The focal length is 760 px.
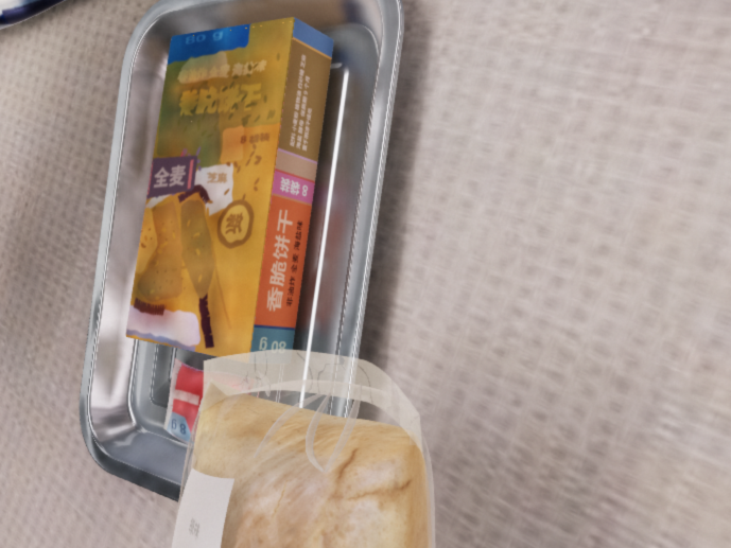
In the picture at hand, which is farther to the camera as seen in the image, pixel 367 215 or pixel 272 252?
pixel 272 252

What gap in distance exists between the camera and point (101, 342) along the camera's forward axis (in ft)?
1.349

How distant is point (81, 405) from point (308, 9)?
24.2 cm

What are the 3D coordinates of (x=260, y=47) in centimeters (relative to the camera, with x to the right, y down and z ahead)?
(-4.7, -10.0, 34.2)

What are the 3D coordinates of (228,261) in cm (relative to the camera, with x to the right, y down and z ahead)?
(-6.2, -0.6, 33.9)

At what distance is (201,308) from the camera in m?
0.347

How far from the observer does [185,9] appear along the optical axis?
1.293 feet

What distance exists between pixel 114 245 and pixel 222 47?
5.03 inches

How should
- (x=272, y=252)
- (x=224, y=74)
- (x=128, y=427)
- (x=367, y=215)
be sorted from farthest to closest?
(x=128, y=427)
(x=224, y=74)
(x=272, y=252)
(x=367, y=215)

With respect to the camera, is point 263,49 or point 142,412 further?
point 142,412

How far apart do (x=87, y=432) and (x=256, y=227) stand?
16.8cm

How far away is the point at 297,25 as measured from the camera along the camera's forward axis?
0.333m

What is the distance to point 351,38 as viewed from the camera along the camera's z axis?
0.351 meters

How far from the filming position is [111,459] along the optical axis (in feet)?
1.286

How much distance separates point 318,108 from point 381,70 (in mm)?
44

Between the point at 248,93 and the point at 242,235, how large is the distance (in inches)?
2.52

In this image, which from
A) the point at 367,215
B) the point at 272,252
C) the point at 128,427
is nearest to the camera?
the point at 367,215

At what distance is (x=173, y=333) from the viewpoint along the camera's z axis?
0.356m

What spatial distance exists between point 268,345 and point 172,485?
0.305 ft

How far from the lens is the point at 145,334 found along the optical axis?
368 mm

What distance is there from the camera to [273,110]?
0.333 m

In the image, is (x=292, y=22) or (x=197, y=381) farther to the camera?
(x=197, y=381)

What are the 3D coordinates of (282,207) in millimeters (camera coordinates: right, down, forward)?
(-37, -29, 335)
